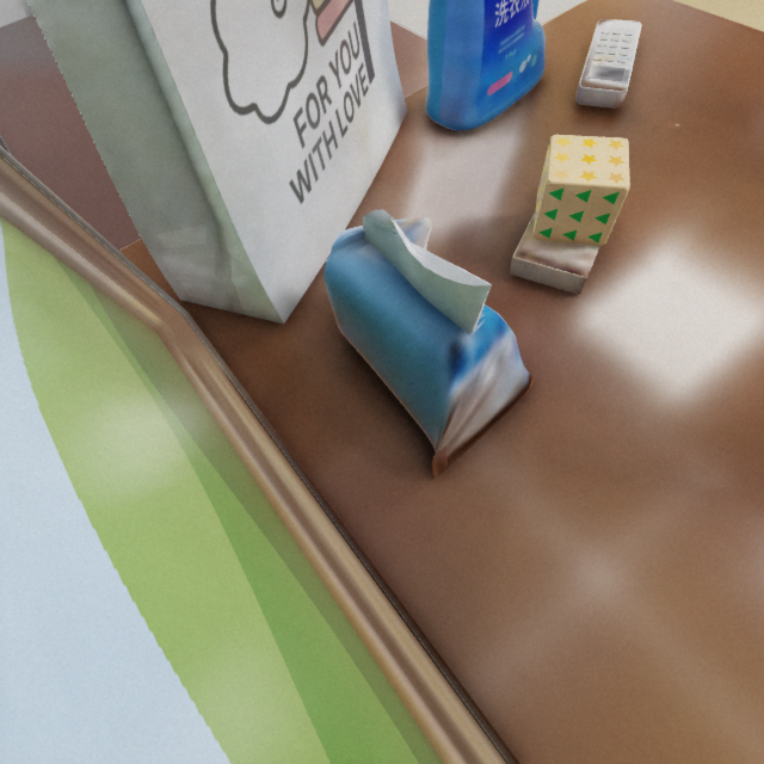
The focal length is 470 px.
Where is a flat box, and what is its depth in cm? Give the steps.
Position in the image: (572, 276)
Endpoints: (520, 241), (588, 273)
Size in the image = √((588 − 520)² + (273 − 241)²) = 75 px
Physical size ≈ 6.0 cm
Depth = focal length × physical size / size in the image = 470 × 6.0 / 75 = 37.6 cm
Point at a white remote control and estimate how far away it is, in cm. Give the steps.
Position in the image: (617, 59)
Endpoints: (586, 57), (632, 68)
Size in the image = √((632 − 586)² + (68 − 57)²) = 47 px
Physical size ≈ 5.0 cm
Depth = focal length × physical size / size in the image = 470 × 5.0 / 47 = 50.0 cm
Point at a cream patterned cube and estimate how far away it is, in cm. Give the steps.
Position in the image: (581, 171)
Endpoints: (539, 185), (627, 193)
Size in the image = √((627 − 539)² + (193 − 185)²) = 88 px
Physical size ≈ 6.6 cm
Depth = focal length × physical size / size in the image = 470 × 6.6 / 88 = 35.2 cm
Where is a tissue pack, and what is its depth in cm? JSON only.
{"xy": [425, 379], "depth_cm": 28.3}
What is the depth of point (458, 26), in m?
0.42
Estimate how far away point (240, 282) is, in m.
0.37
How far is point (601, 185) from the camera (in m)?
0.33
